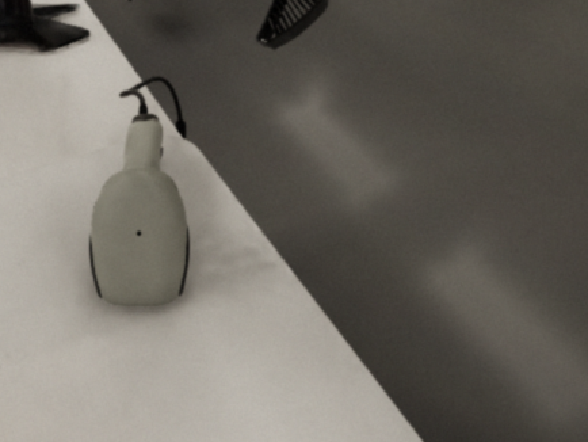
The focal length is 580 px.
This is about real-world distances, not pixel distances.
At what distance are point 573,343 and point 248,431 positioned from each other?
48.51 inches

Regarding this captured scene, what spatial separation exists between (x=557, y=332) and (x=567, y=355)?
59mm

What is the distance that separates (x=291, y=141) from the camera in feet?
5.750

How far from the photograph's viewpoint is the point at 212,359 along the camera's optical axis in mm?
392

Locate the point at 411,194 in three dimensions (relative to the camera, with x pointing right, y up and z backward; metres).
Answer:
(0.324, 0.077, -1.664)

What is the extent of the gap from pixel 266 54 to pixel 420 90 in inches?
22.00

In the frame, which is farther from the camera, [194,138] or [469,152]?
[469,152]

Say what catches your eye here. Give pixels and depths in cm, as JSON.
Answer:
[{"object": "black scanner stand", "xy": [16, 30], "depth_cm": 67.5}, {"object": "light grey scanner", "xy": [153, 221], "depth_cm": 38.1}]

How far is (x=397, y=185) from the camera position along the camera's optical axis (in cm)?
168.3

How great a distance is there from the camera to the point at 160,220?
0.382 m

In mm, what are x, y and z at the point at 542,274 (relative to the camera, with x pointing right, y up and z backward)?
(617, -131, -1527)

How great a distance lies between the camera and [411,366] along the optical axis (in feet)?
4.227

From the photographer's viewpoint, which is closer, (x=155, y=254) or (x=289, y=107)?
(x=155, y=254)

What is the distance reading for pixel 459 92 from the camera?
205.7cm

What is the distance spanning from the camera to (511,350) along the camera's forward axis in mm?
1357

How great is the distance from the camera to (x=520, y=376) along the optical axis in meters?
1.315

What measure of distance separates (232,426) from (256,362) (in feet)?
0.154

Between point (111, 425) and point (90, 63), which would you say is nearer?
point (111, 425)
